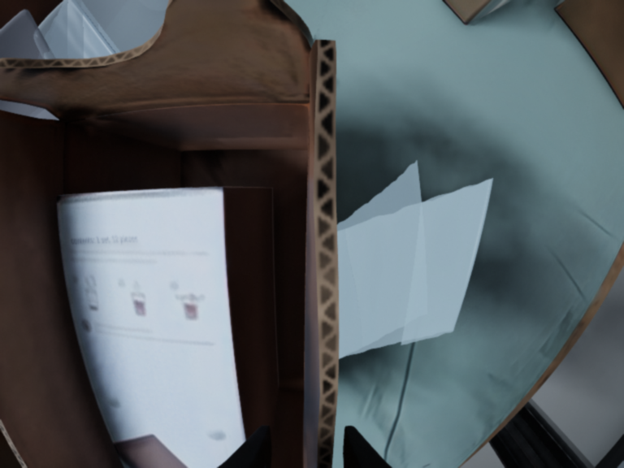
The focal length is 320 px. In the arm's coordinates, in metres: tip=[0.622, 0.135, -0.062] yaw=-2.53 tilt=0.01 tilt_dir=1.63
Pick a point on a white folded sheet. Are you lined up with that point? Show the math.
White folded sheet: at (386, 246)
Where the gripper would land: (307, 429)
Offset right in the picture ≈ 0.056 m
Offset up in the picture ≈ 0.042 m
Picture right, in the arm's axes = (cos(yaw), sin(yaw)) = (cos(-2.53), sin(-2.53)) = (-0.819, -0.574)
Picture up, in the arm's axes = (-sin(yaw), cos(yaw)) = (0.574, -0.819)
Move = offset right · picture right + offset up · picture up = 0.056 · (-0.819, -0.574) + 0.042 · (0.574, -0.819) = (-0.022, -0.067) m
Target = tip + move = (0.622, 0.135) + (-0.022, -0.067) = (0.600, 0.068) m
Length of the move = √((-0.022)² + (-0.067)²) = 0.071 m
Lined up (within 0.02 m)? 0.071 ≥ 0.02, so no
